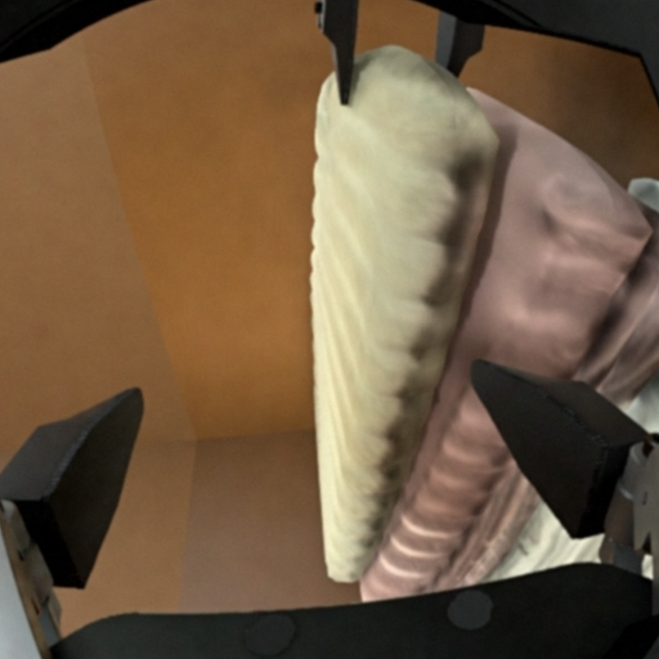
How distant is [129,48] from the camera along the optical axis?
1.024 ft

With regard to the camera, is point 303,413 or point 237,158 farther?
point 303,413

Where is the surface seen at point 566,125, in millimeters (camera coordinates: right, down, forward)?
(215, -184, 384)

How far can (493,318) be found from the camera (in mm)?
206

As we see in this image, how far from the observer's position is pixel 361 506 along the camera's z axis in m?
0.293

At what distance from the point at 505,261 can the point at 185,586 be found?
1.348 feet

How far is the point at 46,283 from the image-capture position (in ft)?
1.388

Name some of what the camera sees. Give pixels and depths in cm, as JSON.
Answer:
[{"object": "folded cream ribbed towel", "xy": [420, 160], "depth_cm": 17.3}]

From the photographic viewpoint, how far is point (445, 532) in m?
0.291

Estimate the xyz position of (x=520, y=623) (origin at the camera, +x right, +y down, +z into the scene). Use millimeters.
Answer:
(19, 28, 40)

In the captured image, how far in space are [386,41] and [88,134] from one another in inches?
9.75

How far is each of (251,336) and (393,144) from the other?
1.113 ft

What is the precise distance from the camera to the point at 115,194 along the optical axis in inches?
15.07

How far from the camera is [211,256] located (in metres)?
0.431

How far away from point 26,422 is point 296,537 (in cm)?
37.0

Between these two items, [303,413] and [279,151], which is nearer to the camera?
[279,151]

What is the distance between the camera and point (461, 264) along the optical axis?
200 millimetres

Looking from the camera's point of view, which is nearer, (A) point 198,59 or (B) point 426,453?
(B) point 426,453
